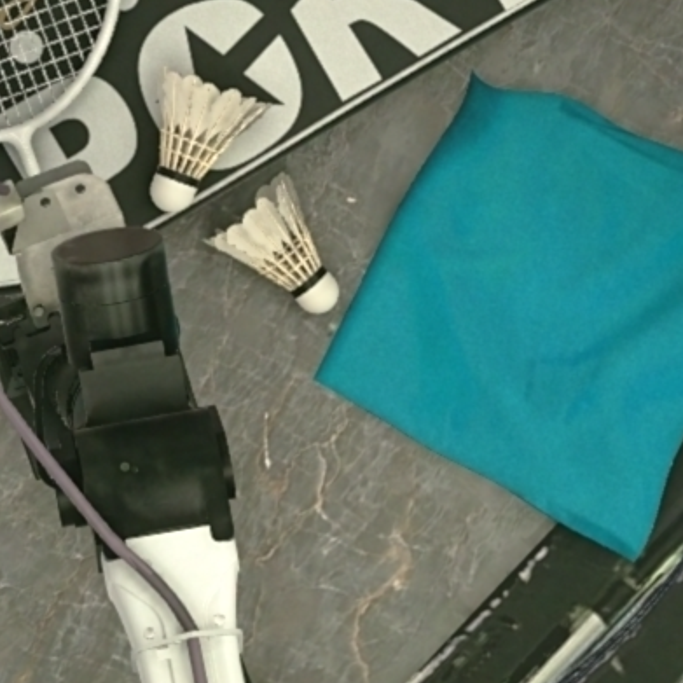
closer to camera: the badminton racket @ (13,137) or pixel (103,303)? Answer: Pixel (103,303), I think.
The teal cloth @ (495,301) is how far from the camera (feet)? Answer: Approximately 6.9 ft.
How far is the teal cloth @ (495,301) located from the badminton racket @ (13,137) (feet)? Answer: I get 1.0 ft.
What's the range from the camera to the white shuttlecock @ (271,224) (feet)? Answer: 6.8 ft or so.
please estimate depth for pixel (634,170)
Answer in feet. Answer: Close to 7.0 ft.
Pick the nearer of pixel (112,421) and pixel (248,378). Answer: Pretty sure it's pixel (112,421).
